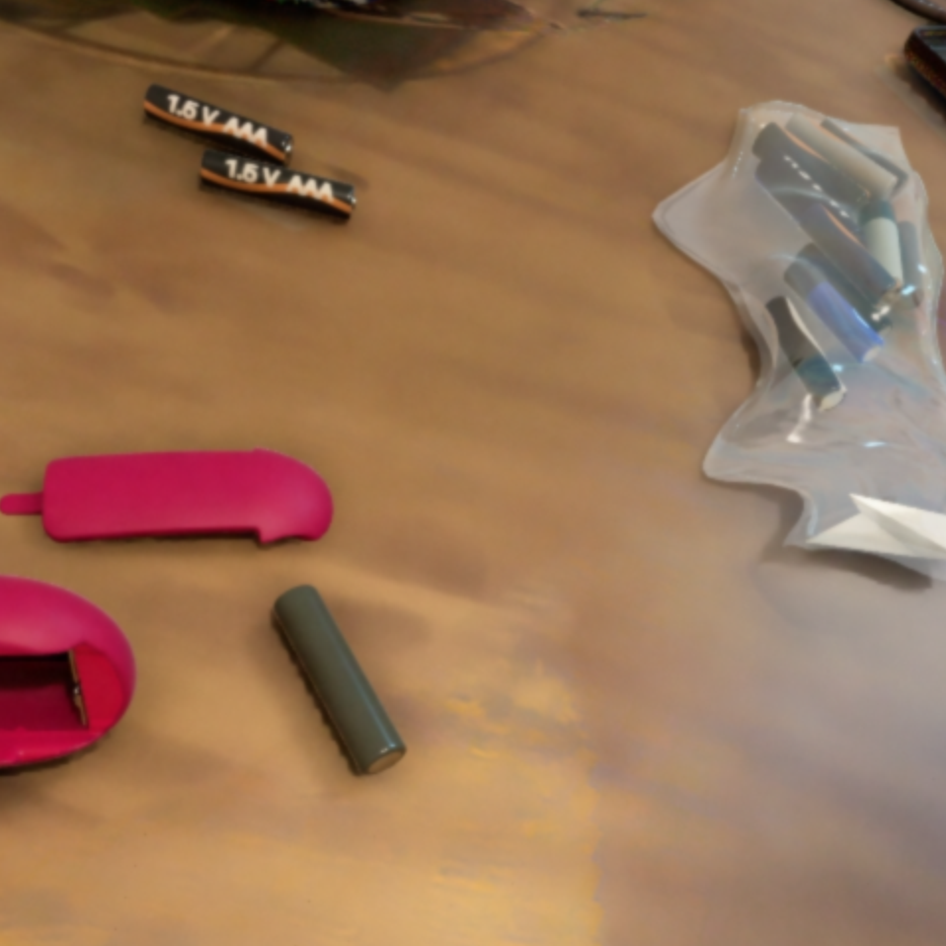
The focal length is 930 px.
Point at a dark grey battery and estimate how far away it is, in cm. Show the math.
Pixel: (295, 607)
Endpoints: (289, 590), (388, 767)
Apparent size = √((388 - 289)² + (767 - 590)²) = 203 px
True size ≈ 4.4 cm
Depth = focal length · true size / apparent size = 930 · 4.4 / 203 = 20.2 cm
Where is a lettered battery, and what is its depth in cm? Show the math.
Pixel: (287, 188)
Endpoints: (201, 166), (355, 203)
Apparent size = √((355 - 201)² + (203 - 166)²) = 158 px
True size ≈ 4.4 cm
Depth = focal length · true size / apparent size = 930 · 4.4 / 158 = 25.9 cm
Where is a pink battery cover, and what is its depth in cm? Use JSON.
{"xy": [267, 508], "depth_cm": 21.2}
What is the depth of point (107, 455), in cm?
21.1
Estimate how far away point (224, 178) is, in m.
0.272
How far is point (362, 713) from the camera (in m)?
0.188
